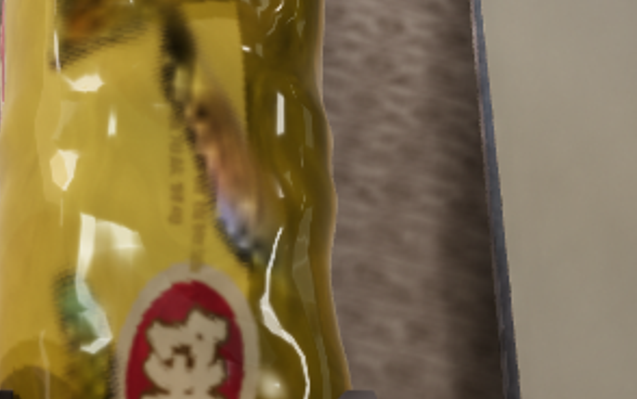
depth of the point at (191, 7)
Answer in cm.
I'd say 14.2cm.
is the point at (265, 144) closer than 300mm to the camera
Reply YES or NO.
YES
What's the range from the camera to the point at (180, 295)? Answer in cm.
Somewhere near 13.1cm.
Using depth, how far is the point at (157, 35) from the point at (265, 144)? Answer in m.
That's roughly 0.019m.
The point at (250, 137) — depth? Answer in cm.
Its depth is about 13.8cm.
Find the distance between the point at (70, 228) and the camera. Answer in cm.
About 13.3cm.
